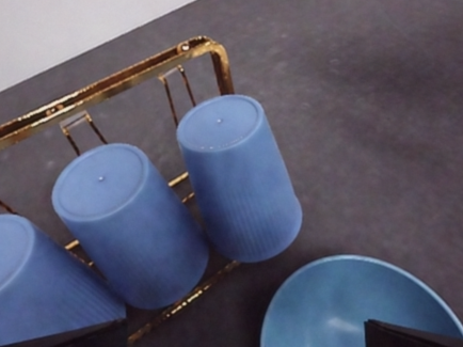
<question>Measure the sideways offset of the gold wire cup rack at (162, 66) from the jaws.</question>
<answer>Left by 0.049 metres.</answer>
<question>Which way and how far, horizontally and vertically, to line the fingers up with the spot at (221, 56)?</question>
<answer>Left by 0.013 metres and up by 0.144 metres.</answer>
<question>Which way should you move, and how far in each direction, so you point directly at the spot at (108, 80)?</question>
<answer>Left by 0.083 metres and up by 0.118 metres.</answer>
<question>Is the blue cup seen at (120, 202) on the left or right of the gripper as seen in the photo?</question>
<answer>Left.</answer>
